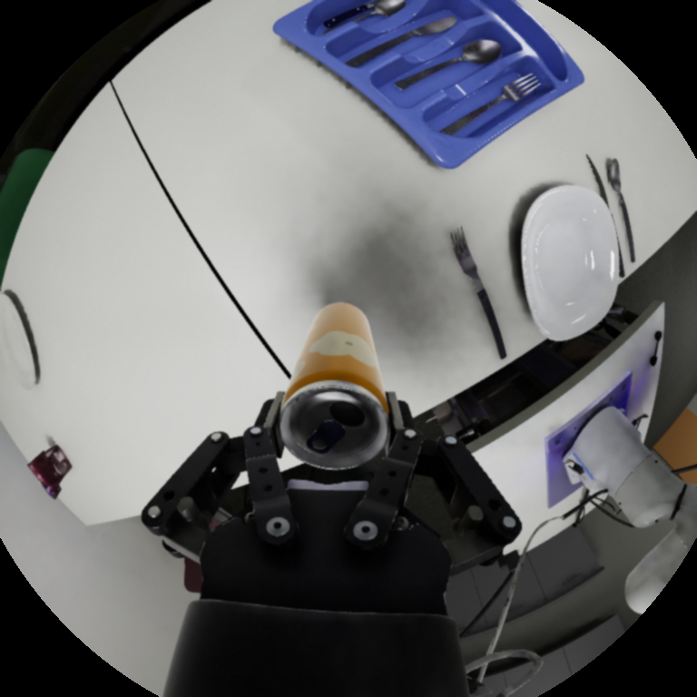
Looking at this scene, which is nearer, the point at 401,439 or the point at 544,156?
the point at 401,439

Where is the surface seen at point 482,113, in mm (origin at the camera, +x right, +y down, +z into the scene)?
(167, -293, 222)

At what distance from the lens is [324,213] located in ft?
0.916

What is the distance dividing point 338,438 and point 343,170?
27.5 centimetres

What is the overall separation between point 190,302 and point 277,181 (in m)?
0.188

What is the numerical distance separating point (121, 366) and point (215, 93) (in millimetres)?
433

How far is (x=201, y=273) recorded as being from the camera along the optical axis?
0.983ft

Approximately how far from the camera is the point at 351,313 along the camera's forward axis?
22.8 centimetres

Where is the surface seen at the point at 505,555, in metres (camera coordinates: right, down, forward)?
(0.520, 0.689, 0.616)

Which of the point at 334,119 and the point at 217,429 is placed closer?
the point at 334,119

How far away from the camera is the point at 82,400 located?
0.377m

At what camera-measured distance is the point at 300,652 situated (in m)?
0.024

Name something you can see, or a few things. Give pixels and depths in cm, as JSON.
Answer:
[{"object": "ribbed fork", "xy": [458, 122], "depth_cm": 22.7}, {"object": "white plate", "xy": [580, 240], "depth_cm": 27.7}, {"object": "orange drink can", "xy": [347, 403], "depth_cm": 12.7}, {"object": "blue cutlery tray", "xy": [407, 58], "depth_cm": 18.3}, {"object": "knife", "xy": [353, 62], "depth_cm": 19.4}]

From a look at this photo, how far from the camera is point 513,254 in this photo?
297 mm

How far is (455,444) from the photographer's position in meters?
0.109

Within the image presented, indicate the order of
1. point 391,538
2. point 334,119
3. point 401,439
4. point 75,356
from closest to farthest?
point 391,538 → point 401,439 → point 334,119 → point 75,356

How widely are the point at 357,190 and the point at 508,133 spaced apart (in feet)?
0.736

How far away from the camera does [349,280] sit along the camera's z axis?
0.310 m
